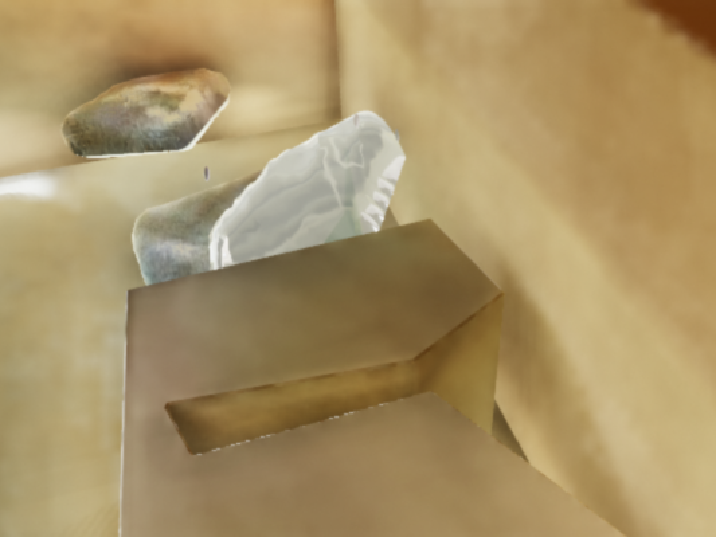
Give me the difference in range between the spot at pixel (379, 341) and the spot at pixel (691, 467), the first being farther.
Answer:
roughly 3 cm
For the spot at pixel (323, 334) and the spot at pixel (176, 7), which is farther from the camera?
Answer:
the spot at pixel (176, 7)
So how far away from us is the spot at pixel (112, 277) in this picture?
Answer:
roughly 22 cm
Give me the range from the camera to the spot at pixel (51, 340).
Answer:
roughly 20 cm
From this vantage point, how far off is the spot at pixel (427, 109)?
Answer:
roughly 18 cm
Can you estimate how far the spot at pixel (112, 277) is from the spot at pixel (427, 109)?
Answer:
roughly 9 cm
